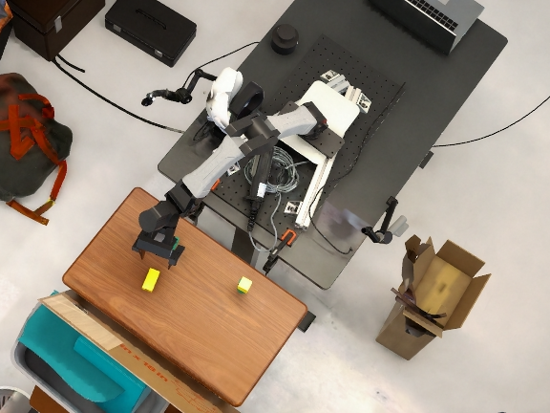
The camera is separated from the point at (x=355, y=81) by 3.29 m.
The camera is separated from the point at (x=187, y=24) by 4.07 m.
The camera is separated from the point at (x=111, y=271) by 3.06 m.
